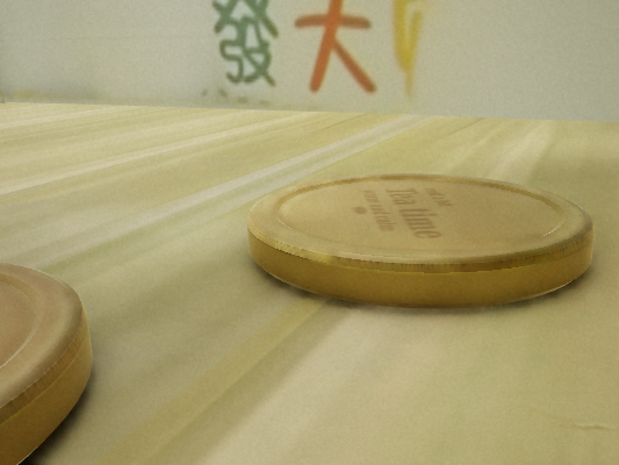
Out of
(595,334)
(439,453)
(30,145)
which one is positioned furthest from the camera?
(30,145)

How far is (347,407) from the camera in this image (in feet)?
0.28

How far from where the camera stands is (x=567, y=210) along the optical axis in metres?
0.14

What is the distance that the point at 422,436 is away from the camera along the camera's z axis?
0.257 ft

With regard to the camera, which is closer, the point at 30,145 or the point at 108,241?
the point at 108,241

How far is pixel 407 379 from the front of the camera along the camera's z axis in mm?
91

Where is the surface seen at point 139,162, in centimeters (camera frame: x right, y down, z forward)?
(-6.8, -2.8, 25.9)

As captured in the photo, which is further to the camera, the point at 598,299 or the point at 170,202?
the point at 170,202

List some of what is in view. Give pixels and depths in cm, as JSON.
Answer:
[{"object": "wooden coaster", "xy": [451, 235], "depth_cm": 12.7}]

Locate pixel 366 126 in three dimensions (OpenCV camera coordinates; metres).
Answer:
(0.031, -0.058, 0.350)

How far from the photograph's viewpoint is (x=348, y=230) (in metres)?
0.13

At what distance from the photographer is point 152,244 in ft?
0.51

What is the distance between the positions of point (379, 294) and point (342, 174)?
0.387 feet

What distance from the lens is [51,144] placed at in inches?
12.13

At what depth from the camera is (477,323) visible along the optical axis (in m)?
0.11

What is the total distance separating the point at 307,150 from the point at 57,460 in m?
0.21

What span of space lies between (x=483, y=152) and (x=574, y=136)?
0.07 m
